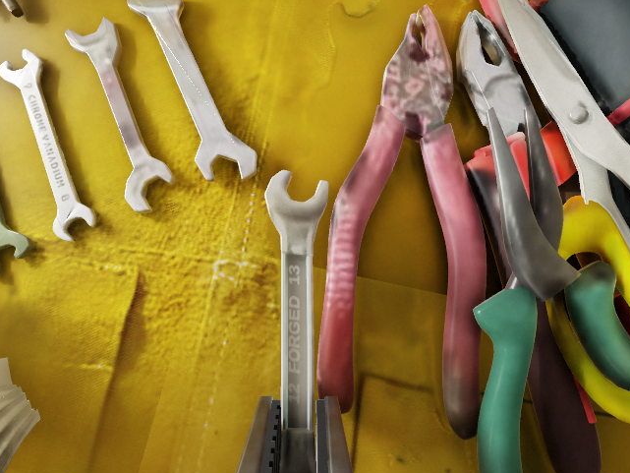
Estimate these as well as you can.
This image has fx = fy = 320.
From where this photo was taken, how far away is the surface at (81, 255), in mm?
162 millimeters
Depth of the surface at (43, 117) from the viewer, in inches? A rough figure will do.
7 inches
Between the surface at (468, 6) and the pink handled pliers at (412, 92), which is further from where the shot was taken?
the surface at (468, 6)
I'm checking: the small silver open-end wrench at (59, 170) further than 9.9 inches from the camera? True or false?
false
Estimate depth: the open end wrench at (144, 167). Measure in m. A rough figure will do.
0.17 meters
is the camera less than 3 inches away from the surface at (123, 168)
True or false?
false
